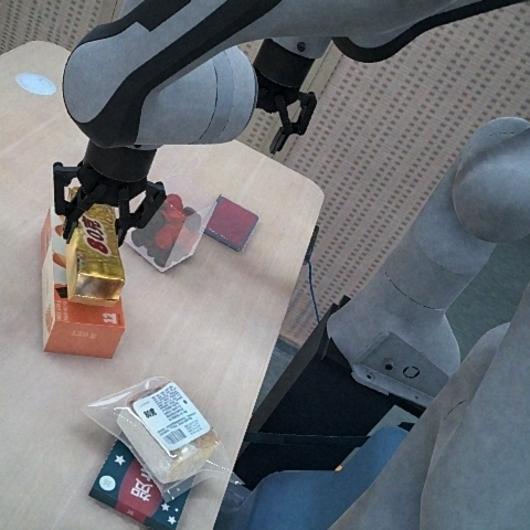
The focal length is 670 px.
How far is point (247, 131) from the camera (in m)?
1.76
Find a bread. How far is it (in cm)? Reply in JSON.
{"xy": [163, 447], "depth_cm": 68.3}
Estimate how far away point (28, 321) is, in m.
0.82
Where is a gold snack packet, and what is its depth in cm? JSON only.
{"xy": [101, 279], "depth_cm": 75.3}
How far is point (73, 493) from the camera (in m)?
0.68
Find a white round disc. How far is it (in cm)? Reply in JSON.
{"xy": [40, 81], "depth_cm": 127.4}
